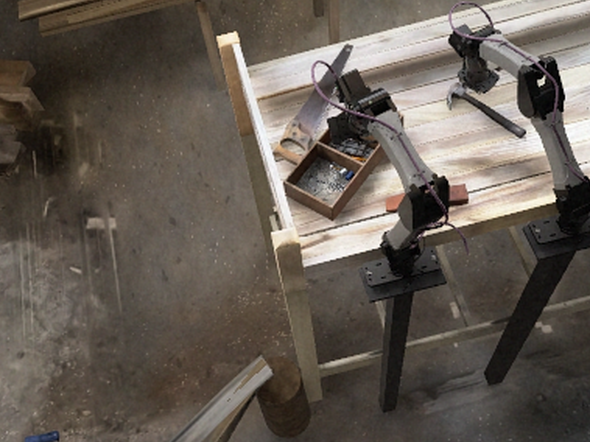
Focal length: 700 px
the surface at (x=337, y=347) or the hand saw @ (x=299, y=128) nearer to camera the hand saw @ (x=299, y=128)
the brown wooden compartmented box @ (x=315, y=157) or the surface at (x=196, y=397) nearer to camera the brown wooden compartmented box @ (x=315, y=157)
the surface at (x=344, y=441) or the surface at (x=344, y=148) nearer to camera the surface at (x=344, y=148)
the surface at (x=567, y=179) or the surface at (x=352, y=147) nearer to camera the surface at (x=567, y=179)
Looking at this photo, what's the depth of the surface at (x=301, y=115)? 2.19 metres
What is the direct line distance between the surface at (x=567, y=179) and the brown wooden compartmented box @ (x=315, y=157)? 0.70 metres
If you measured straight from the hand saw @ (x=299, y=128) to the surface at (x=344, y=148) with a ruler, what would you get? 0.16 metres
